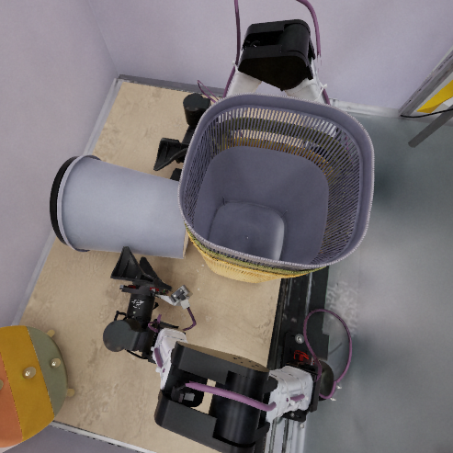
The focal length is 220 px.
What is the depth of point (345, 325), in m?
0.587
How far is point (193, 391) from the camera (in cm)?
29.7
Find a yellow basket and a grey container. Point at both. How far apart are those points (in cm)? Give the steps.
Yellow basket: at (261, 273), depth ≈ 35.6 cm
Grey container: at (234, 188), depth ≈ 55.6 cm
Difference across the image ≈ 19.0 cm
Depth difference = 55.6 - 35.6 = 20.0 cm
Total distance = √(difference across the image² + depth difference²) = √(19.0² + 20.0²) = 27.6 cm
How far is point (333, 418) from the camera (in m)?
0.551
